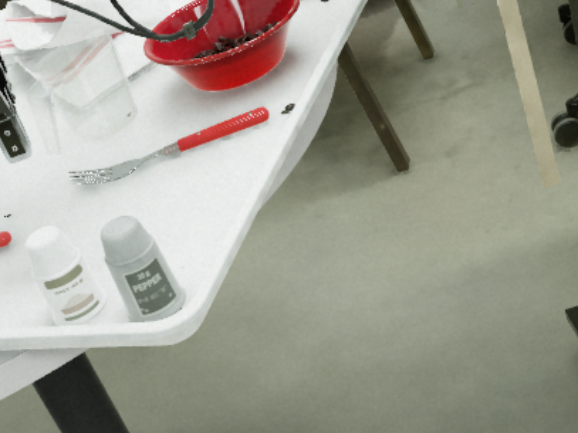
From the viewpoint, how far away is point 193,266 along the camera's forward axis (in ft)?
2.52

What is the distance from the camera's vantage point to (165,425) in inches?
69.51

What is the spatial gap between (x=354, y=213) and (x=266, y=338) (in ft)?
1.22

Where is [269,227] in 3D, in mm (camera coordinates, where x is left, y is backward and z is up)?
(42, -2171, -24)

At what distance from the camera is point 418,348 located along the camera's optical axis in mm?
1723

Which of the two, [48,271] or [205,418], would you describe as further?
[205,418]

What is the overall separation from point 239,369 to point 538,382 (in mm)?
523

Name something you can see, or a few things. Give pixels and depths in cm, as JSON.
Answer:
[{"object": "small white bottle", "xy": [73, 297], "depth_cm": 74.0}, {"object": "grey shaker", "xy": [137, 266], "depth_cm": 69.9}, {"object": "red handled utensil", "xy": [176, 146], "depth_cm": 92.2}]

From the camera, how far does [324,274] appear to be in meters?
1.97

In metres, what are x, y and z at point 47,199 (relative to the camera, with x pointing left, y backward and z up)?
(0.221, -0.937, 0.016)

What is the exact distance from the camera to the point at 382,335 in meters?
1.78

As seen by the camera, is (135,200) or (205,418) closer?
(135,200)

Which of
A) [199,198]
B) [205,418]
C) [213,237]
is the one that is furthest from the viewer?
[205,418]

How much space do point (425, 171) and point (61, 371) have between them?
1096 mm

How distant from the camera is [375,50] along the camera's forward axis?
8.895ft

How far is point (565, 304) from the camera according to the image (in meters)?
1.70

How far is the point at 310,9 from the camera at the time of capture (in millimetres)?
1108

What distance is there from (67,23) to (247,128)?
0.30 meters
